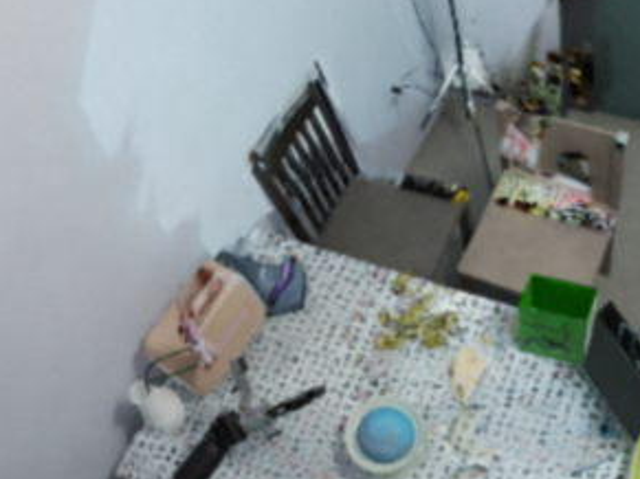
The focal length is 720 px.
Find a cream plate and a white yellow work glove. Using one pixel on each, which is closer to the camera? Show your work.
Cream plate: at (383, 466), depth ≈ 167.7 cm
White yellow work glove: at (476, 361), depth ≈ 186.3 cm
Comparison: 167.7 < 186.3
Answer: cream plate
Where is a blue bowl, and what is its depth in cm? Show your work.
Position in the image: (388, 433)
Edges: (356, 435), (415, 435)
Size in the image = 415 − 356 = 59 px
Physical size ≈ 14.2 cm
Distance from the camera = focal length × physical size ÷ size in the image = 720 × 14.2 ÷ 59 = 173.3 cm
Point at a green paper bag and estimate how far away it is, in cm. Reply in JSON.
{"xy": [555, 326], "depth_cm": 167.3}
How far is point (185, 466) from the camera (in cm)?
160.5
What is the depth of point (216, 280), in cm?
188.6
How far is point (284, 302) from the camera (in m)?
2.09
